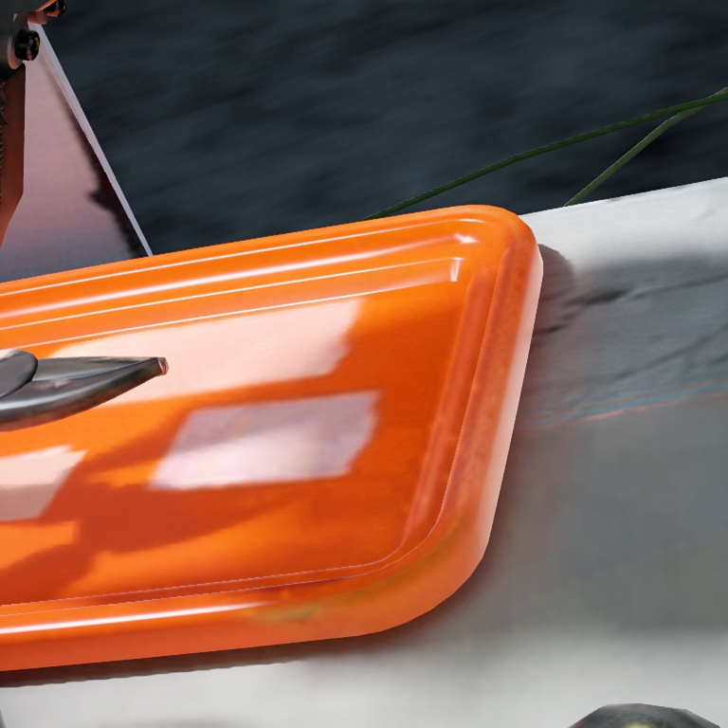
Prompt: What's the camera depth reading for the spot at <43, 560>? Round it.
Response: approximately 33 centimeters

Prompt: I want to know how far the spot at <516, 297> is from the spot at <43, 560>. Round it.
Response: approximately 10 centimeters

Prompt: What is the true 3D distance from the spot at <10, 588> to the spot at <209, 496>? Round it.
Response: approximately 4 centimeters

